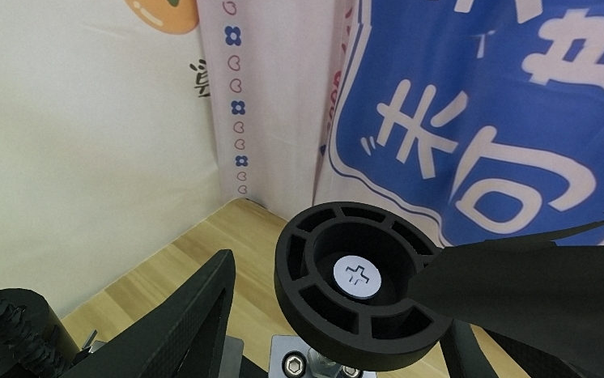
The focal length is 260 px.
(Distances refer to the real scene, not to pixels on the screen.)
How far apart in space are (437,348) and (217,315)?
485 mm

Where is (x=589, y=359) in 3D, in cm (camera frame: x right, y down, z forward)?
(1.3, 0.8, 1.1)

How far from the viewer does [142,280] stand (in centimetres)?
50.2

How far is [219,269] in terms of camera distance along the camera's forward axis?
88 mm

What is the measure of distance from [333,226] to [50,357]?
0.136 metres

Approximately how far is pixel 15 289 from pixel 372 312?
0.200m

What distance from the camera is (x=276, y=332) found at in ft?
1.438

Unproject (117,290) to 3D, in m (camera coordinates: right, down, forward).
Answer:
(-0.346, 0.195, 0.484)

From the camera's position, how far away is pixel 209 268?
0.288 feet

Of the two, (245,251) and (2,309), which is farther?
(245,251)

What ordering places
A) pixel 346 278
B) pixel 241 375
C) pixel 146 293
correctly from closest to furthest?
1. pixel 346 278
2. pixel 241 375
3. pixel 146 293

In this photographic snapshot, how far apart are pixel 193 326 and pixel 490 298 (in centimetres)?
7.4

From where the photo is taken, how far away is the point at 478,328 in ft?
1.514

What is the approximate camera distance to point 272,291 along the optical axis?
0.497 m

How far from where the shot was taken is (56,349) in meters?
0.143

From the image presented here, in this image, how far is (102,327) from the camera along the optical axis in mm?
430

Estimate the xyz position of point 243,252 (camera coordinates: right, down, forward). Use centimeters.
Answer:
(-12.9, 14.7, 56.7)

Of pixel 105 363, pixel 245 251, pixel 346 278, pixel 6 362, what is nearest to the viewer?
pixel 105 363

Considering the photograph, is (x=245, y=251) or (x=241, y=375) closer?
(x=241, y=375)

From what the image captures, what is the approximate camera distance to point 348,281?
85 mm

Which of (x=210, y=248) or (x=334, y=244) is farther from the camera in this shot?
(x=210, y=248)

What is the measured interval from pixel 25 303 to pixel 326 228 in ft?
0.578

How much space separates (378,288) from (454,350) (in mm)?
34
